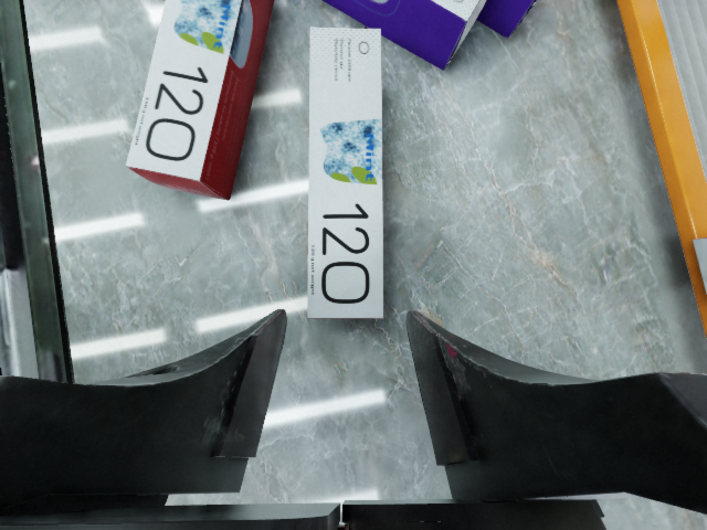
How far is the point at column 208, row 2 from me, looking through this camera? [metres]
Depth: 0.16 metres.
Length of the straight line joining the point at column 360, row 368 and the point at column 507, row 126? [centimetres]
I'd say 23 centimetres.
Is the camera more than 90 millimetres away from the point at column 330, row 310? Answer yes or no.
yes
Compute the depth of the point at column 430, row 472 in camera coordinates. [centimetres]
Somewhere near 18 centimetres.
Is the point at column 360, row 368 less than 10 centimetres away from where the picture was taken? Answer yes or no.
no
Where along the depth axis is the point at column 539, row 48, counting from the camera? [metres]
0.20 metres or so.
